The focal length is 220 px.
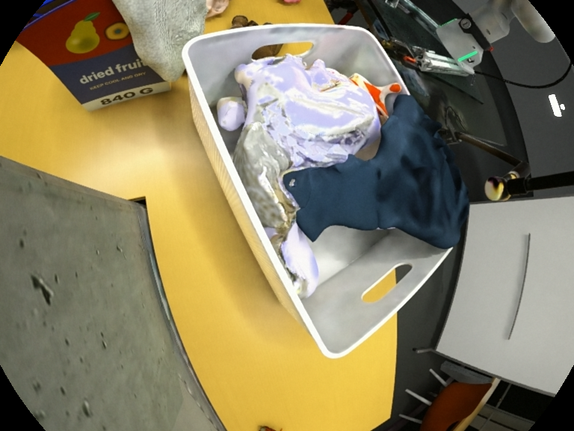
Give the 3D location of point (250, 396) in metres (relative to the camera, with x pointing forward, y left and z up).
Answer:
(0.330, 0.071, -0.353)

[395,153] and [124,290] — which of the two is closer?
[124,290]

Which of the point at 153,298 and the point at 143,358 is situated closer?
the point at 143,358

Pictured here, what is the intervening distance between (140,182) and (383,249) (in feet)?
1.434

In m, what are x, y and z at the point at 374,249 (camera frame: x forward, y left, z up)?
(0.411, -0.171, -0.067)

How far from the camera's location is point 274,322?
354 mm

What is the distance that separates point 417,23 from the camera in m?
0.449

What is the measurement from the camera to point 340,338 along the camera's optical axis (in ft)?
0.762

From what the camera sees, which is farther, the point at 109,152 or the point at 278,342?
the point at 278,342

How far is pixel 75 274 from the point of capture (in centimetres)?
10.1

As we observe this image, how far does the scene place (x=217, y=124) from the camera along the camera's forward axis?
0.331 meters

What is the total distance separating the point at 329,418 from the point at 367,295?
1.152 feet

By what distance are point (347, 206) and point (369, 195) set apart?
29mm

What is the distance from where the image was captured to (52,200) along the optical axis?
8.6cm

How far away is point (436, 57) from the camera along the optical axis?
0.379 metres

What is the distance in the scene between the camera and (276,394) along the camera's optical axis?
1.140 feet

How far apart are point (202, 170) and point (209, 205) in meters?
0.055
